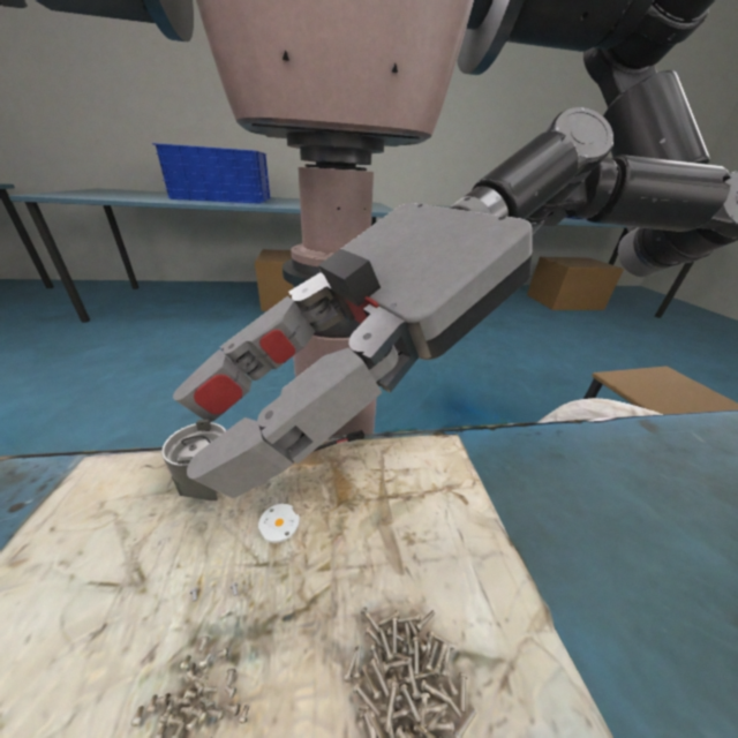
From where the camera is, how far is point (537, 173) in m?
0.255

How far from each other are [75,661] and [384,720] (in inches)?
6.27

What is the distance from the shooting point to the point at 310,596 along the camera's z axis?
19.0cm

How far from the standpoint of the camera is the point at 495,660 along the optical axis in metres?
0.168

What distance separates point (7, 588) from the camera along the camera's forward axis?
0.180m

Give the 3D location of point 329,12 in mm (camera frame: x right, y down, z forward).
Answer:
(-35, -315, 274)

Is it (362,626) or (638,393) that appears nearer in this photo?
(362,626)

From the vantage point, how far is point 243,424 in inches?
7.53

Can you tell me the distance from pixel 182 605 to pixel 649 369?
150.5 centimetres

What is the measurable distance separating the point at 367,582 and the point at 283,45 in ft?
1.462

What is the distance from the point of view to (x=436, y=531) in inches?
9.03

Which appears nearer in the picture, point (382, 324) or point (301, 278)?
point (382, 324)

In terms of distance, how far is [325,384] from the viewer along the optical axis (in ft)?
0.605

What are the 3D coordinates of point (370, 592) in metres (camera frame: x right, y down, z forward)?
(0.001, 0.140, 0.194)

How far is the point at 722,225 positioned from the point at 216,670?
1.973ft

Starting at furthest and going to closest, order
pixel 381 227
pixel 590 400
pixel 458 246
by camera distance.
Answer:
pixel 590 400, pixel 381 227, pixel 458 246

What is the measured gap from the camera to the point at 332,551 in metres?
0.214

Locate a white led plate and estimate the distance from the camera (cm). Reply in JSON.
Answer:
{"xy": [283, 518], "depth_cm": 22.9}
